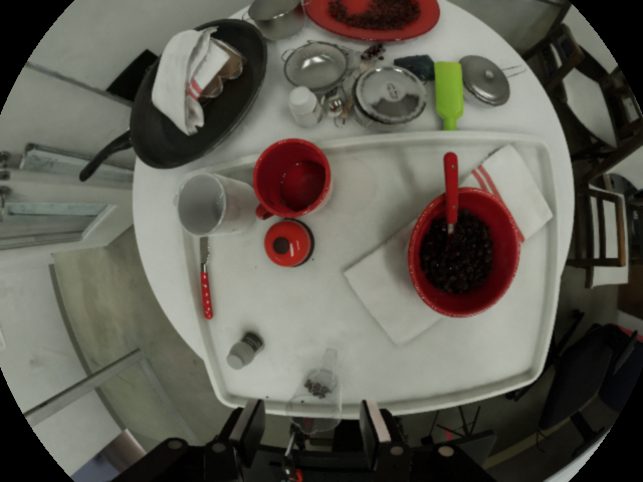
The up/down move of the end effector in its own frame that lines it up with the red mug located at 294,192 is 0.16 meters up.
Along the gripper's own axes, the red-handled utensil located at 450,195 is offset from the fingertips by 0.15 meters to the right, 0.14 meters up and 0.13 meters forward.
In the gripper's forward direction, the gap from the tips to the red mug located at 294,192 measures 0.22 meters.
